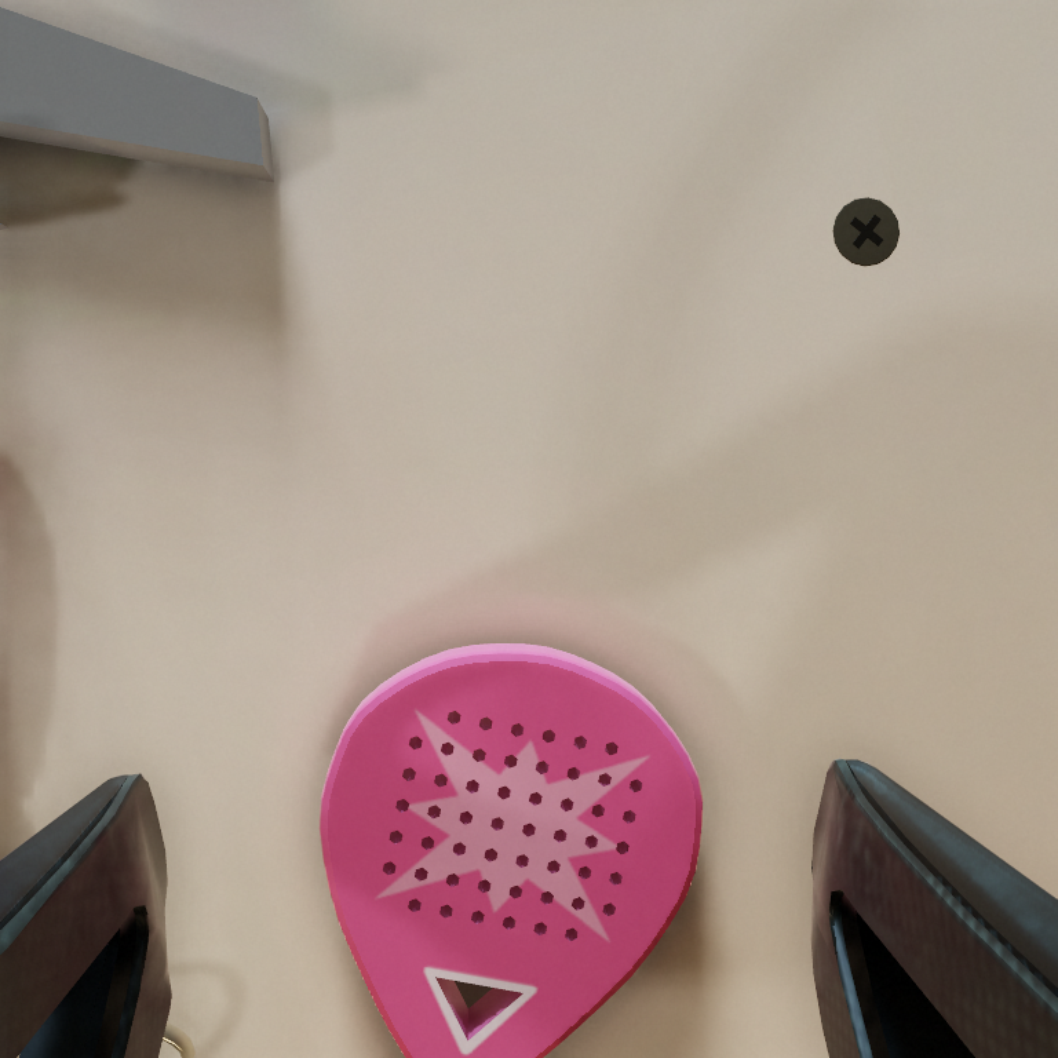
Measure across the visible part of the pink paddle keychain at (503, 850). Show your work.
Physical span ≈ 4.2 cm
Opposite edges: (322, 850), (699, 850)
Span in the image = 699 - 322 = 377 px
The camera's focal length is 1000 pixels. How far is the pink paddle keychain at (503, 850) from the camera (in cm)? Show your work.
Distance = focal length · physical span / span in the image = 1000 · 4.2 / 377 = 11.1 cm
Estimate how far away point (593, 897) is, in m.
0.113
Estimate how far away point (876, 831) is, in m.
0.084
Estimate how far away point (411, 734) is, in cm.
11.1
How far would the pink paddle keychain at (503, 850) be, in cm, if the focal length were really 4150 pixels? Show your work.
Distance = focal length · physical span / span in the image = 4150 · 4.2 / 377 = 46.2 cm
